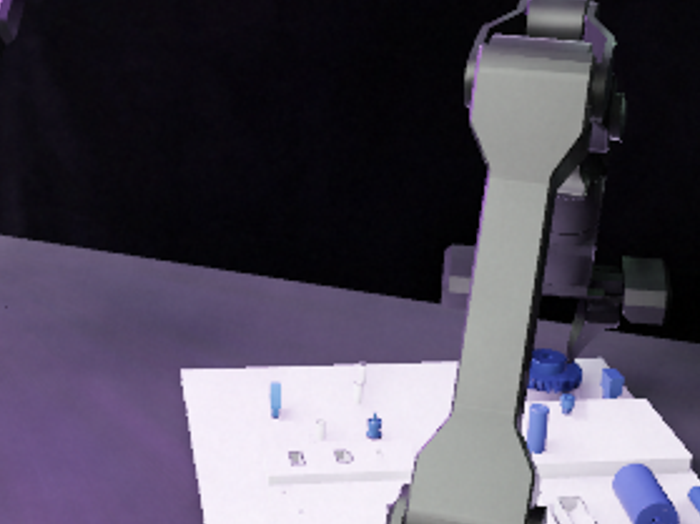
Estimate depth: the large blue cylinder located at column 648, row 500.
(A) 229 cm
(B) 106 cm
(C) 491 cm
(D) 50 cm
=> B
Estimate how far the spot at pixel column 176, row 402 lies from the spot at pixel column 608, row 492 in the physical scene.
(A) 37 cm
(B) 22 cm
=> A
For this image, is the camera closer to the spot at pixel column 477, row 99 or not, when compared with the spot at pixel column 176, row 402?
(A) Yes
(B) No
=> A
Report the depth value at the spot at pixel column 608, row 492.
(A) 114 cm
(B) 56 cm
(C) 465 cm
(D) 230 cm
=> A
I'm trying to tell which is farther from the camera, the spot at pixel column 623, row 457 or the spot at pixel column 503, row 264.
(A) the spot at pixel column 623, row 457
(B) the spot at pixel column 503, row 264
=> A
is the camera less than 49 cm away from the spot at pixel column 595, row 206
(A) Yes
(B) No
=> B
Q: distance between the spot at pixel column 623, row 457 and the large blue cylinder located at column 648, row 500?
(A) 37 cm
(B) 19 cm
(C) 10 cm
=> C
Say the depth of the spot at pixel column 21, row 319.
(A) 280 cm
(B) 141 cm
=> B
